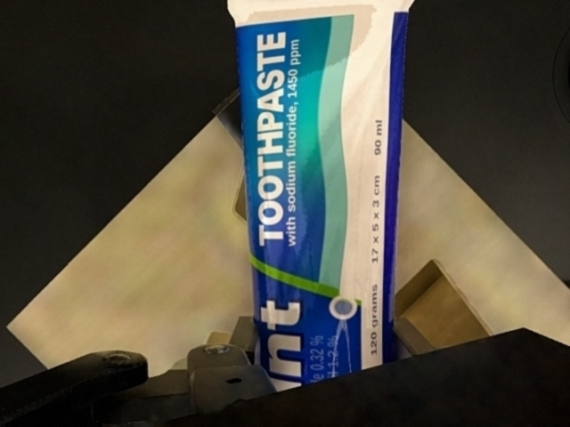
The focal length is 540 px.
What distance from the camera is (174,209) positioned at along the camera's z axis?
0.178 meters

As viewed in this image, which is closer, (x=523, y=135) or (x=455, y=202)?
(x=455, y=202)

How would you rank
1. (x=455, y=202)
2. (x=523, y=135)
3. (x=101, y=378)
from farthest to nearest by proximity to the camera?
(x=523, y=135) > (x=455, y=202) > (x=101, y=378)

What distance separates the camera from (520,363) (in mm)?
22

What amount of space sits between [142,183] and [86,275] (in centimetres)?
14.6

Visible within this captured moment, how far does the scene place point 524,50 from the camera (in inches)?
12.37

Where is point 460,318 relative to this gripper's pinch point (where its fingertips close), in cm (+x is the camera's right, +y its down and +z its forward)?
(6.9, 0.7, 8.8)

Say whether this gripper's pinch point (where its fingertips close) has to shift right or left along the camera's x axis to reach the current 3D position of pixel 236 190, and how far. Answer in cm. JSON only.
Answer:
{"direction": "left", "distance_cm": 2.6}

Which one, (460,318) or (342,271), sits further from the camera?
(460,318)

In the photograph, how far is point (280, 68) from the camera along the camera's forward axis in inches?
5.62

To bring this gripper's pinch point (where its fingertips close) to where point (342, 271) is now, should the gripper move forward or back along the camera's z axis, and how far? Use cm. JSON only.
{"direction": "back", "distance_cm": 2.4}

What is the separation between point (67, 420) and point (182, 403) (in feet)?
0.066

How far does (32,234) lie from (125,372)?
0.254 meters

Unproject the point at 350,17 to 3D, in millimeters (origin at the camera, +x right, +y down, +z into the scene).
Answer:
(18, -53, 144)

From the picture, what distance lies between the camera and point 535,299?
0.178 meters

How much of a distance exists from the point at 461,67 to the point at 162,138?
0.180 meters

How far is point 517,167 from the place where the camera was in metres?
0.316

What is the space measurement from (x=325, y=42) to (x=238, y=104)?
43 millimetres

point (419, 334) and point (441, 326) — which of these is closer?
point (419, 334)

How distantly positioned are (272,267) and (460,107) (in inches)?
8.74

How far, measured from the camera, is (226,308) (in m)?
0.179

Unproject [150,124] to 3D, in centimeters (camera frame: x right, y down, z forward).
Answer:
(-7.9, -5.3, 31.8)

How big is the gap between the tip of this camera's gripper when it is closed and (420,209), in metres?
0.058

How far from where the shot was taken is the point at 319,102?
13.8 cm

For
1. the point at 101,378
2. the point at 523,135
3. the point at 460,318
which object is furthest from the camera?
the point at 523,135

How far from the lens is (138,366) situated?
10.0 cm

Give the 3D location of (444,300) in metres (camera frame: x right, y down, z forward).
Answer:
(0.081, 0.044, 0.275)
